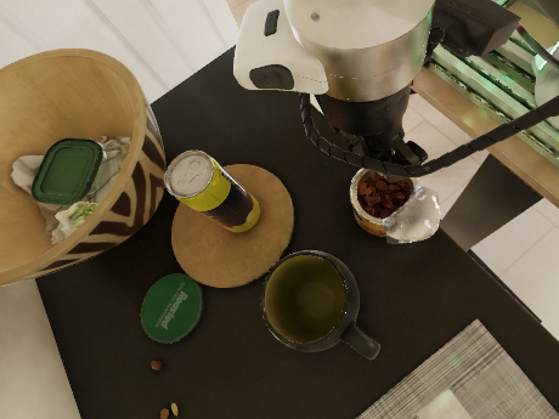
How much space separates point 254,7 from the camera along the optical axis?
22.3cm

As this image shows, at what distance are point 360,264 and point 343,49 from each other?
30.3cm

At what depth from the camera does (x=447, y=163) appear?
0.744 feet

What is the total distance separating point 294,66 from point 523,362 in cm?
39.1

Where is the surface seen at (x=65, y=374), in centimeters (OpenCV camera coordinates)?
(-26.9, 21.2, 48.3)

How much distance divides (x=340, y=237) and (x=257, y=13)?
291 mm

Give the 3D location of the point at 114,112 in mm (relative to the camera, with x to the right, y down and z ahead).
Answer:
(-240, -153, 524)

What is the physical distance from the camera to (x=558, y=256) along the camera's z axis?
0.93 m

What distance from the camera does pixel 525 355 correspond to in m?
0.32

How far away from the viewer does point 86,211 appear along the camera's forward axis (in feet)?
1.39

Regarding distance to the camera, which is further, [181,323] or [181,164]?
[181,323]

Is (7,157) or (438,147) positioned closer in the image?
(7,157)

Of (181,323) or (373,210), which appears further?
(181,323)

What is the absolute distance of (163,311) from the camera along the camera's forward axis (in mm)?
467

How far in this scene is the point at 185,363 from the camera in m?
0.44

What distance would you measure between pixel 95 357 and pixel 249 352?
0.21 metres

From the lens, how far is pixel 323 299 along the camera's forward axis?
1.321 ft
